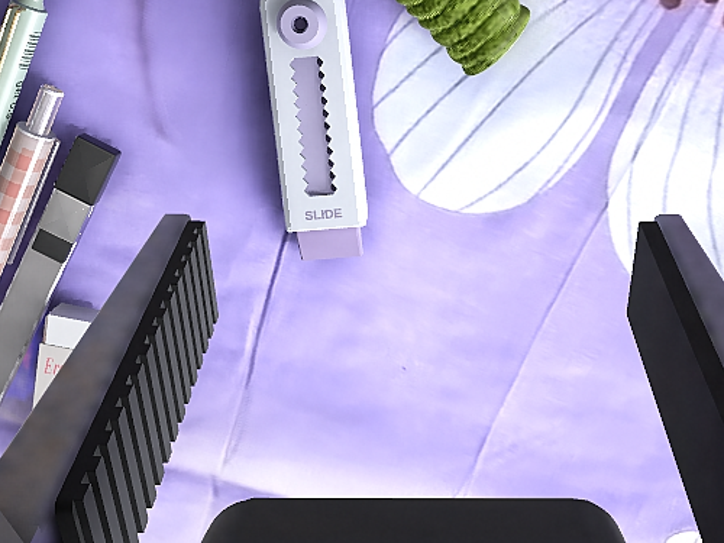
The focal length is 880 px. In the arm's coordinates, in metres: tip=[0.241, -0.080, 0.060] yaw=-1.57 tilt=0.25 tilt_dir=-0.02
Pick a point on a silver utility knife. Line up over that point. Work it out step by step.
Silver utility knife: pixel (0, 342)
Going straight down, the gripper lands at: (422, 147)
Gap right in the image ≈ -0.122 m
Gap up in the image ≈ -0.056 m
Image right, in the arm's axes = (cos(yaw), sin(yaw)) = (cos(-1.57), sin(-1.57)) = (0.001, -1.000)
Image up, in the arm's axes = (-sin(yaw), cos(yaw)) = (1.000, 0.001)
Move = gap right · image right + gap up · image up = -0.122 · (0.001, -1.000) + (-0.056) · (1.000, 0.001) = (-0.056, 0.122) m
Goal = tip + move = (0.241, -0.080) + (-0.056, 0.122) = (0.185, 0.042) m
Distance to move = √((-0.056)² + 0.122²) = 0.134 m
Lined up to begin with (within 0.02 m)? 0.134 ≥ 0.02, so no
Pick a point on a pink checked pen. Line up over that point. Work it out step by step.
Pink checked pen: pixel (18, 206)
Going straight down, the gripper lands at: (422, 147)
Gap right in the image ≈ -0.111 m
Gap up in the image ≈ -0.015 m
Image right, in the arm's axes = (cos(yaw), sin(yaw)) = (cos(-1.57), sin(-1.57)) = (0.001, -1.000)
Image up, in the arm's axes = (-sin(yaw), cos(yaw)) = (1.000, 0.001)
Move = gap right · image right + gap up · image up = -0.111 · (0.001, -1.000) + (-0.015) · (1.000, 0.001) = (-0.015, 0.111) m
Goal = tip + move = (0.241, -0.080) + (-0.015, 0.111) = (0.226, 0.031) m
Distance to move = √((-0.015)² + 0.111²) = 0.112 m
Lined up to begin with (within 0.02 m)? 0.112 ≥ 0.02, so no
